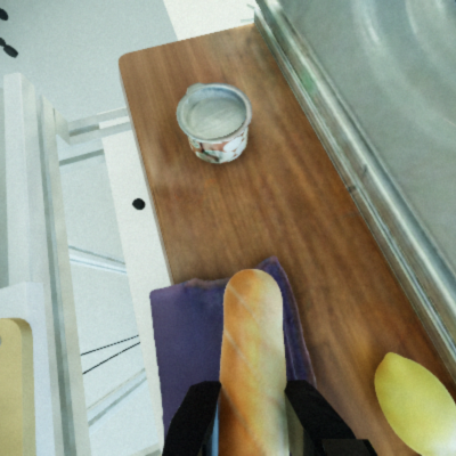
Report the horizontal and vertical correction that brings the gripper in line with the round container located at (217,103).
left: 1.2 inches, up: 7.8 inches
Estimate how far from the lens the round container is.
8.2 inches
What forward advance puts the fingertips level with the yellow lemon?
0.6 inches
What lateral and vertical jog brings the TCP onto the line toward the yellow lemon?
right: 3.5 inches, down: 0.9 inches
